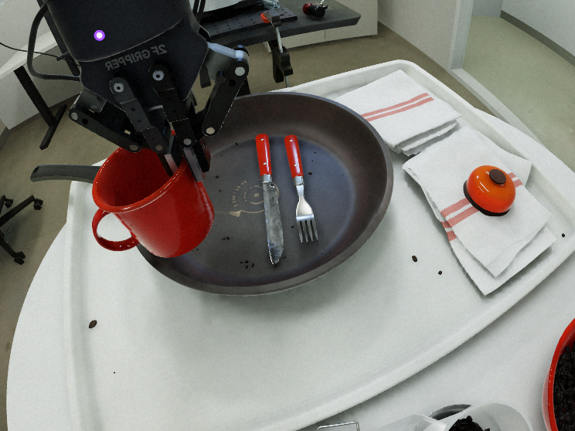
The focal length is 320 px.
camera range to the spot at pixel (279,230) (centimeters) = 35.9
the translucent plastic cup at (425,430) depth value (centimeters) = 16.5
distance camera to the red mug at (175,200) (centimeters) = 22.7
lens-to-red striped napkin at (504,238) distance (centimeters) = 30.6
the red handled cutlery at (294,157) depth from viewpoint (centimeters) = 41.9
